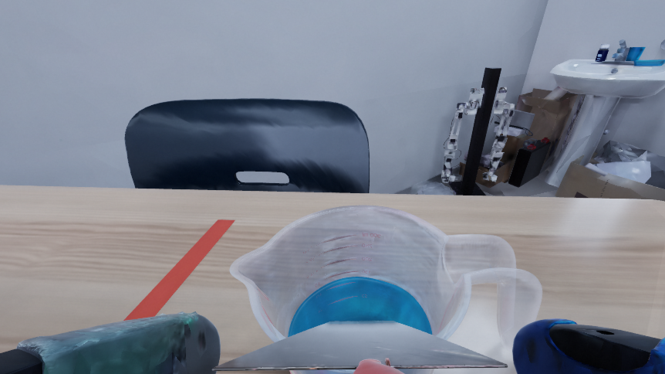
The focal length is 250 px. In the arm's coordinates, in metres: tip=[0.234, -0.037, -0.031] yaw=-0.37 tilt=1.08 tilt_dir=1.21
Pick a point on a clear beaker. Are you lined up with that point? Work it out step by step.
Clear beaker: pixel (312, 276)
Spot straight below the gripper: (367, 340)
Offset right in the picture ~ -0.035 m
Offset up in the picture ~ 0.069 m
Picture right, in the arm's axes = (cos(yaw), sin(yaw)) = (cos(-0.37), sin(-0.37)) = (0.932, -0.362)
Picture up, in the arm's axes = (-sin(yaw), cos(yaw)) = (0.362, 0.932)
Move = offset right * picture right + offset up * picture up = -0.035 * (0.932, -0.362) + 0.069 * (0.362, 0.932) = (-0.008, 0.077) m
New position = tip + move = (0.234, -0.037) + (-0.008, 0.077) = (0.226, 0.040) m
Length of the move = sqrt((-0.008)**2 + 0.077**2) = 0.077 m
Lined up (within 0.02 m)? 0.077 >= 0.02, so no
